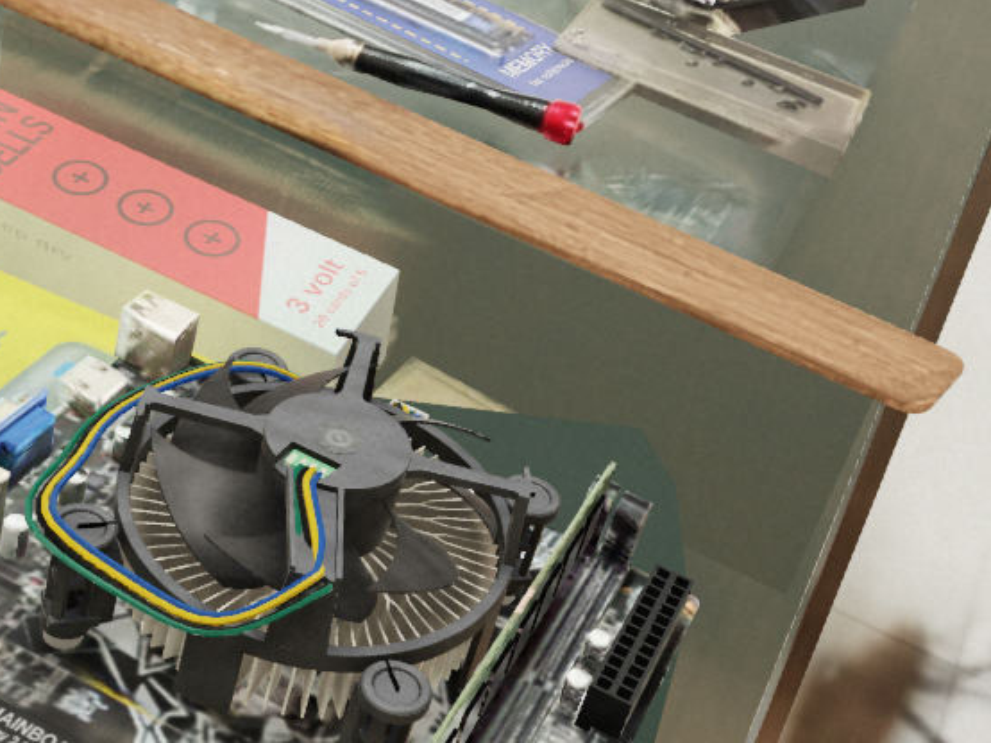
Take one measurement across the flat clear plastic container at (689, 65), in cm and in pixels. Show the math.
Actual size ≈ 13.0 cm
Edge pixels: (576, 17), (853, 135)
Size in pixels = √((853 − 576)² + (135 − 17)²) = 301 px
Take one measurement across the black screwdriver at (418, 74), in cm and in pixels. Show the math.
Actual size ≈ 12.6 cm
Edge pixels: (266, 23), (577, 127)
Size in pixels = √((577 − 266)² + (127 − 23)²) = 328 px
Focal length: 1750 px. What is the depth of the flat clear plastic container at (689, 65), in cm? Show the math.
Distance = focal length × actual size / size in pixels = 1750 × 13.0 / 301 = 75.6 cm
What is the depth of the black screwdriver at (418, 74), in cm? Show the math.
Distance = focal length × actual size / size in pixels = 1750 × 12.6 / 328 = 67.2 cm
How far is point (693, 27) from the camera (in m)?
0.767
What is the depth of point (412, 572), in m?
0.365
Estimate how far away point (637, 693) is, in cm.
39.7
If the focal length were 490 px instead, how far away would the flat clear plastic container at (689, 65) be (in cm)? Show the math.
Distance = focal length × actual size / size in pixels = 490 × 13.0 / 301 = 21.2 cm
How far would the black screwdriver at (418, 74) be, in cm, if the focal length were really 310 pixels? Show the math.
Distance = focal length × actual size / size in pixels = 310 × 12.6 / 328 = 11.9 cm
